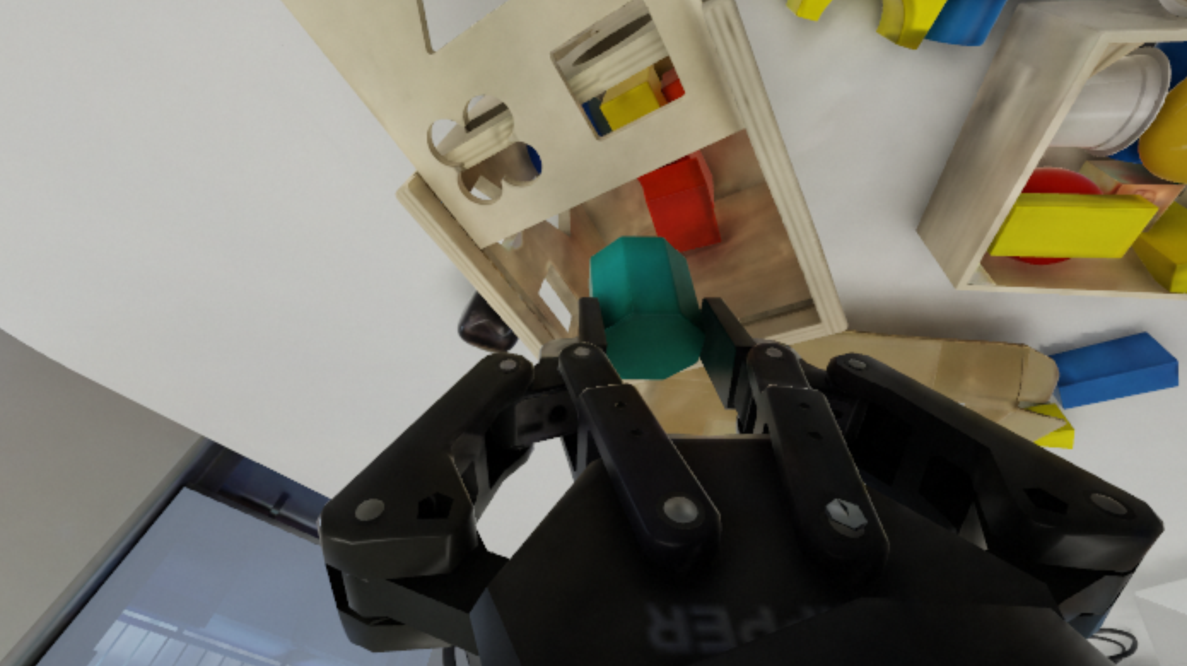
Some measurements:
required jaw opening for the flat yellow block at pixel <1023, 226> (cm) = 3
